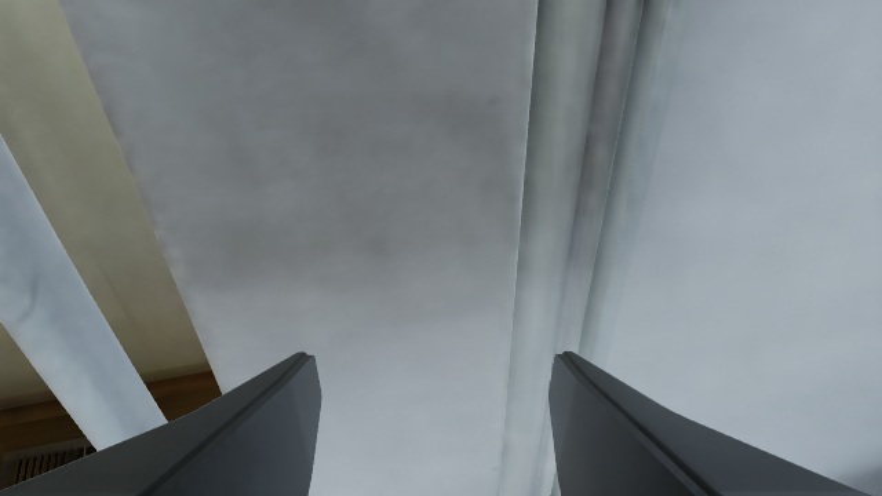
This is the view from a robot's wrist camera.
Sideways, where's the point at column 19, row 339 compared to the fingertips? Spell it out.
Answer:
ninety-five millimetres to the left
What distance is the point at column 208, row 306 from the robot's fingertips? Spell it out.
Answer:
fifty-eight millimetres
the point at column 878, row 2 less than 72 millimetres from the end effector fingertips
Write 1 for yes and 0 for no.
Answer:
0
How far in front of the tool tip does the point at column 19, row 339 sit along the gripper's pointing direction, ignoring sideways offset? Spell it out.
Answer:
thirty-eight millimetres
